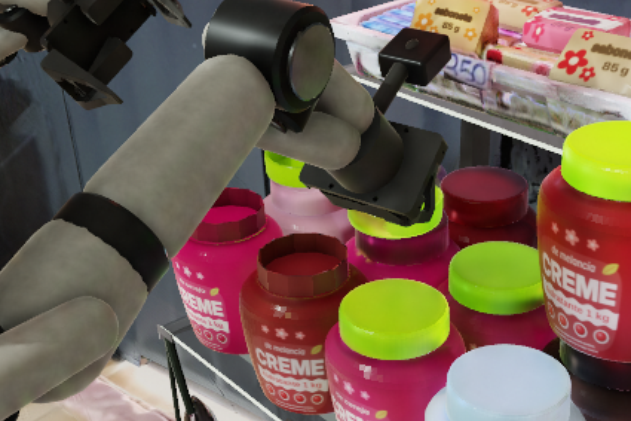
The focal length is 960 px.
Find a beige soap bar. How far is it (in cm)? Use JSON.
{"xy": [603, 67], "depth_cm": 78.5}
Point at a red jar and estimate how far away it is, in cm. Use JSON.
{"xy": [616, 313], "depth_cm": 65.4}
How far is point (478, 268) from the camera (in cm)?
80.4
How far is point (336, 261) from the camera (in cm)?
87.0
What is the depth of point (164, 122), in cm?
52.4
